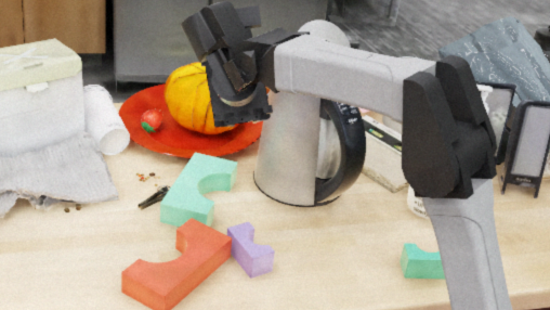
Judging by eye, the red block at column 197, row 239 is 1.16 meters from the camera.
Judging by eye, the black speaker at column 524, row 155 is 1.35 meters from the camera.
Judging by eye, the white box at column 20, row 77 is 1.24 meters from the camera.
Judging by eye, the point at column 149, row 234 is 1.21 meters from the camera.
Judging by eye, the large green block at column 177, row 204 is 1.22 meters from the camera.
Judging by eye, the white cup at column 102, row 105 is 1.38 meters from the camera.
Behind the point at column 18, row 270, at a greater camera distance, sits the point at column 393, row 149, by 0.33 meters.
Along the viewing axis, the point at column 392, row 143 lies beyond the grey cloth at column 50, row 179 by 0.21 meters.
